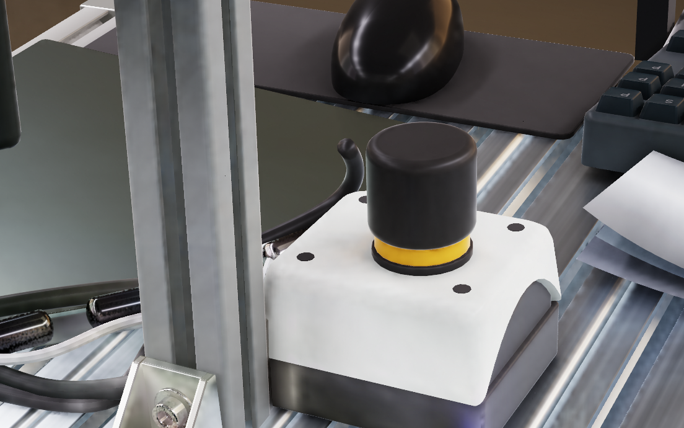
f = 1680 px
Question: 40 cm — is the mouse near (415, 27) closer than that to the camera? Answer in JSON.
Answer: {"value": false}

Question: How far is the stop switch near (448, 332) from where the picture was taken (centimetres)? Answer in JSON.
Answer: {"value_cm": 52.4}

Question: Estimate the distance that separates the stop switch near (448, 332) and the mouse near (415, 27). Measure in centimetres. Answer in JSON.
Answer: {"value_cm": 29.3}

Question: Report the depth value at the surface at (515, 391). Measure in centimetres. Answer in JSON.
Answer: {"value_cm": 55.7}

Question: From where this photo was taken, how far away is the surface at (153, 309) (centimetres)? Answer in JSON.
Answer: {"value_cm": 52.8}

